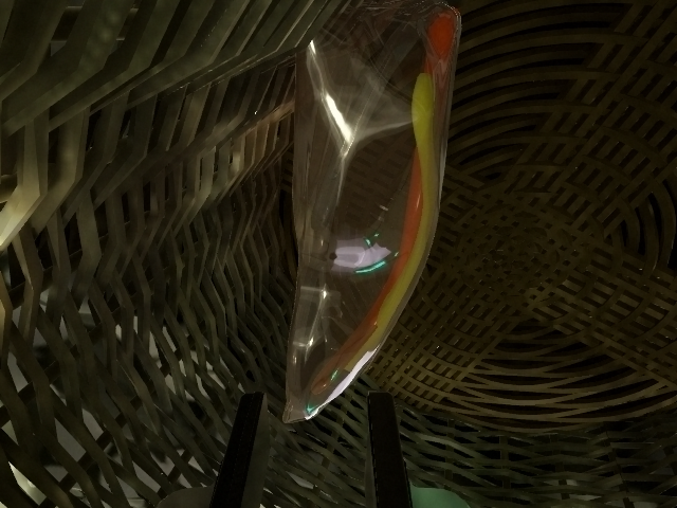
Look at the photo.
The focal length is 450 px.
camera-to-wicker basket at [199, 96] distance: 3.0 in.
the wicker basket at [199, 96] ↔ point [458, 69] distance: 3.3 in.
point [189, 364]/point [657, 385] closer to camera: Point [189, 364].
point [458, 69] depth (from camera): 5.1 in.
